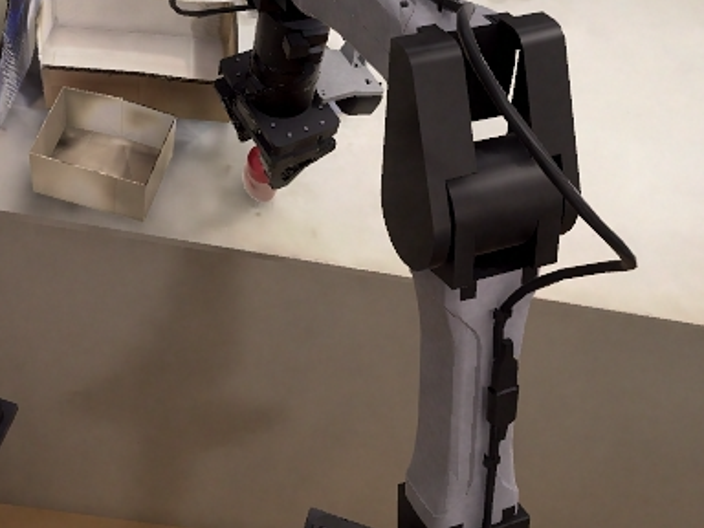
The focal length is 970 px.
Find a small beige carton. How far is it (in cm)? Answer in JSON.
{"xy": [87, 149], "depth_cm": 92.7}
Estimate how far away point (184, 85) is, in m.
0.918
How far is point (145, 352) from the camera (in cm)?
126.7
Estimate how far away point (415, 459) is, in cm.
64.2
